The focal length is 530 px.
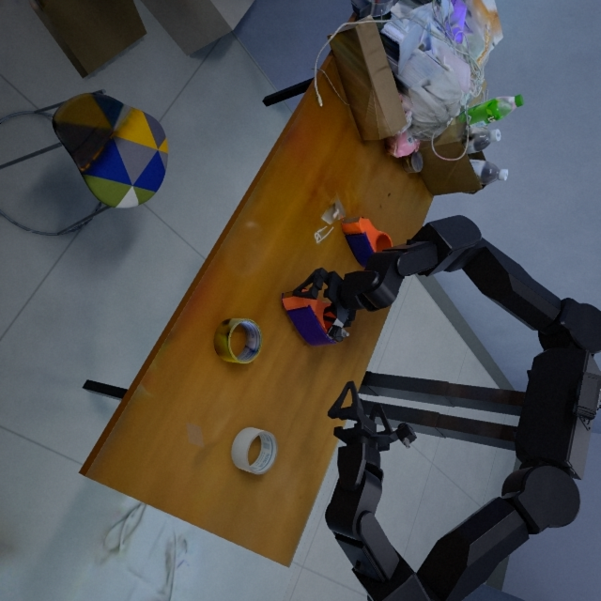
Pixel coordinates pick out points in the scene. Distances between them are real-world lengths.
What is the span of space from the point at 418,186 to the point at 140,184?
2.601 ft

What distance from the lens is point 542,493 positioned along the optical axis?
1054 mm

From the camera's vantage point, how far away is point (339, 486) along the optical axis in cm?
91.5

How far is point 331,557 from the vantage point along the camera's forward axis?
96.21 inches

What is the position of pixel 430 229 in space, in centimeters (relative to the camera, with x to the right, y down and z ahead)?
(27.9, -15.2, 112.9)

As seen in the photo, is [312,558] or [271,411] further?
[312,558]

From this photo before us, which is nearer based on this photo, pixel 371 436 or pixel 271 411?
pixel 371 436

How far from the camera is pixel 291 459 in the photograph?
1177 mm

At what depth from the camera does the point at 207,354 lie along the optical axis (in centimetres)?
101.1

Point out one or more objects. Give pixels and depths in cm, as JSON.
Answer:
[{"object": "clear bottle", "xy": [476, 145], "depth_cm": 141.1}, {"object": "stool", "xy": [115, 143], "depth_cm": 122.2}, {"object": "plain white tape roll", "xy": [265, 436], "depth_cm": 109.2}]

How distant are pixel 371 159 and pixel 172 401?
0.82 m

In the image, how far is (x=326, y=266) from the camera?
1.26 metres

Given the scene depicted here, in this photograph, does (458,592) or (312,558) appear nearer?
(458,592)

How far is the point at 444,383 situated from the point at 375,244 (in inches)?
18.47

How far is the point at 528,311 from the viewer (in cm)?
122.0

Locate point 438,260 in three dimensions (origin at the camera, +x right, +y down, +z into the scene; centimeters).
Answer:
(29.7, -8.6, 113.4)

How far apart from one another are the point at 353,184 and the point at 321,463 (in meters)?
0.69

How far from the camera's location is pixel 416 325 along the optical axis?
117.11 inches
